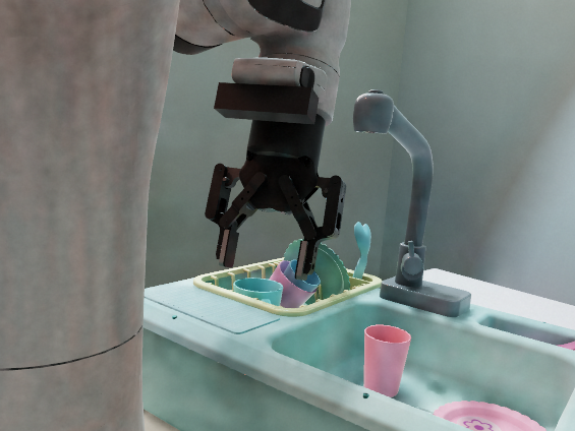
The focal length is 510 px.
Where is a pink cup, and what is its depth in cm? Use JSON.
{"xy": [385, 381], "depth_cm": 43.8}
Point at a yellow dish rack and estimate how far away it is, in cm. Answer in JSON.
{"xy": [357, 284], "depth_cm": 56.8}
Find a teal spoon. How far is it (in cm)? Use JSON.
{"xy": [364, 240], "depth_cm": 58.1}
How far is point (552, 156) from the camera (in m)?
1.420
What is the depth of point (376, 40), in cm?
167.6
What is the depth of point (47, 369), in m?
0.231
